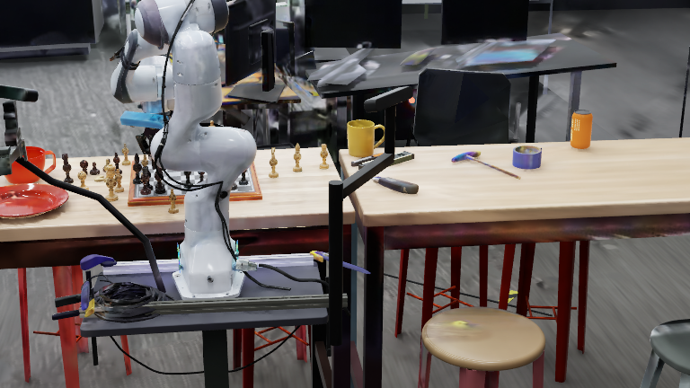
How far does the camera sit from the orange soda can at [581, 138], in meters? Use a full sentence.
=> The z-distance from the camera to the orange soda can at [581, 138] is 3.35 meters.
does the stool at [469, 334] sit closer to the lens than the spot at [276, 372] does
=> Yes.
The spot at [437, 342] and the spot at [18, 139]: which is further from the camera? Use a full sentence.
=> Given the spot at [437, 342] and the spot at [18, 139], the farther one from the lens is the spot at [437, 342].
